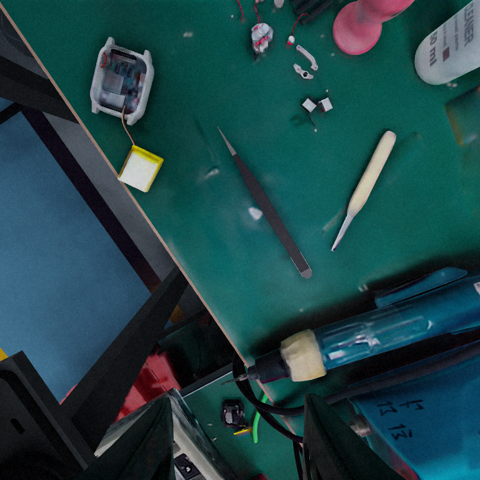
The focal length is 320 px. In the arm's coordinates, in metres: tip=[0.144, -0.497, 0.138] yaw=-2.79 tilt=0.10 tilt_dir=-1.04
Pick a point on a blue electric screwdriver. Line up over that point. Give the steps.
Blue electric screwdriver: pixel (465, 310)
Going straight down, the gripper lands at: (241, 265)
Error right in the picture: about 0.159 m
Error up in the picture: about -0.028 m
Picture right, in the arm's axes = (cos(yaw), sin(yaw)) = (cos(-2.79), sin(-2.79)) = (-0.939, -0.344)
Picture up, in the arm's axes = (-sin(yaw), cos(yaw)) = (0.344, -0.939)
Move = error right * picture right + error up * picture up = 0.159 * (-0.939, -0.344) + (-0.028) * (0.344, -0.939) = (-0.159, -0.028) m
Goal = tip + move = (0.144, -0.497) + (-0.159, -0.028) = (-0.015, -0.525) m
Distance to move = sqrt((-0.159)^2 + (-0.028)^2) = 0.161 m
Lined up to begin with (within 0.02 m)? 0.161 >= 0.02, so no
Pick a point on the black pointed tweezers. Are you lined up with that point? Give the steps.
Black pointed tweezers: pixel (288, 241)
Going straight down, the gripper lands at: (241, 265)
Error right in the picture: about 0.037 m
Error up in the picture: about 0.020 m
Picture right, in the arm's axes = (cos(yaw), sin(yaw)) = (cos(-2.79), sin(-2.79)) = (-0.939, -0.344)
Picture up, in the arm's axes = (-sin(yaw), cos(yaw)) = (0.344, -0.939)
Move = error right * picture right + error up * picture up = 0.037 * (-0.939, -0.344) + 0.020 * (0.344, -0.939) = (-0.028, -0.032) m
Goal = tip + move = (0.144, -0.497) + (-0.028, -0.032) = (0.116, -0.529) m
Distance to move = sqrt((-0.028)^2 + (-0.032)^2) = 0.043 m
Lined up (within 0.02 m)? 0.043 >= 0.02, so no
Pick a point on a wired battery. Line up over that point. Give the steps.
Wired battery: pixel (134, 174)
Going straight down, the gripper lands at: (241, 265)
Error right in the picture: about -0.077 m
Error up in the picture: about 0.074 m
Picture right, in the arm's axes = (cos(yaw), sin(yaw)) = (cos(-2.79), sin(-2.79)) = (-0.939, -0.344)
Picture up, in the arm's axes = (-sin(yaw), cos(yaw)) = (0.344, -0.939)
Move = error right * picture right + error up * picture up = -0.077 * (-0.939, -0.344) + 0.074 * (0.344, -0.939) = (0.098, -0.043) m
Goal = tip + move = (0.144, -0.497) + (0.098, -0.043) = (0.242, -0.540) m
Distance to move = sqrt(0.098^2 + (-0.043)^2) = 0.107 m
Lined up to begin with (within 0.02 m)? 0.107 >= 0.02, so no
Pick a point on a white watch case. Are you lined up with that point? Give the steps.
White watch case: pixel (110, 95)
Going straight down, the gripper lands at: (241, 265)
Error right in the picture: about -0.088 m
Error up in the picture: about 0.128 m
Picture right, in the arm's axes = (cos(yaw), sin(yaw)) = (cos(-2.79), sin(-2.79)) = (-0.939, -0.344)
Picture up, in the arm's axes = (-sin(yaw), cos(yaw)) = (0.344, -0.939)
Move = error right * picture right + error up * picture up = -0.088 * (-0.939, -0.344) + 0.128 * (0.344, -0.939) = (0.127, -0.090) m
Goal = tip + move = (0.144, -0.497) + (0.127, -0.090) = (0.271, -0.587) m
Distance to move = sqrt(0.127^2 + (-0.090)^2) = 0.156 m
Lined up (within 0.02 m)? 0.156 >= 0.02, so no
